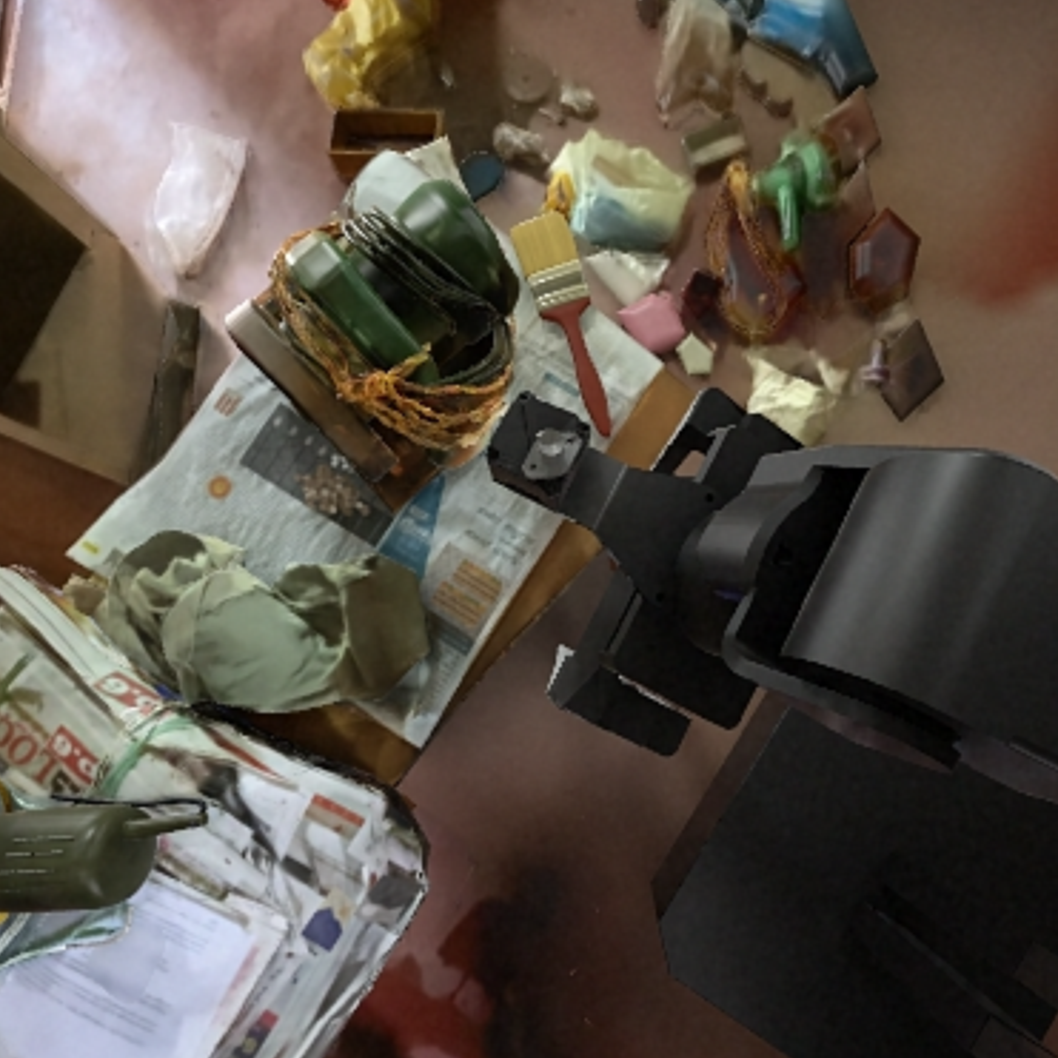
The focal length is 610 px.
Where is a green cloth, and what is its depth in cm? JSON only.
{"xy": [243, 651], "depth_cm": 51.2}
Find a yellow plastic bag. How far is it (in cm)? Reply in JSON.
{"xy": [406, 1], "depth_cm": 143.0}
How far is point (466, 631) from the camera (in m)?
0.588
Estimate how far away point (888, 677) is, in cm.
13.3
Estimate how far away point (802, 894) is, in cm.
102.5
